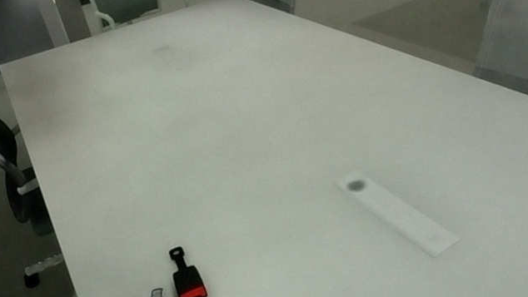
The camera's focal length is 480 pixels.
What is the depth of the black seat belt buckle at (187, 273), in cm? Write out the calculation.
Actual span ≈ 4.7 cm
Edge pixels: (173, 279), (197, 270)
Apparent span = √((197 - 173)² + (279 - 270)²) = 26 px
Depth = focal length · actual span / apparent span = 480 · 4.7 / 26 = 86.8 cm
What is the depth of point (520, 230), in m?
0.915
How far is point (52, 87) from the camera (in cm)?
185.7
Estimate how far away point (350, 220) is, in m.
1.001
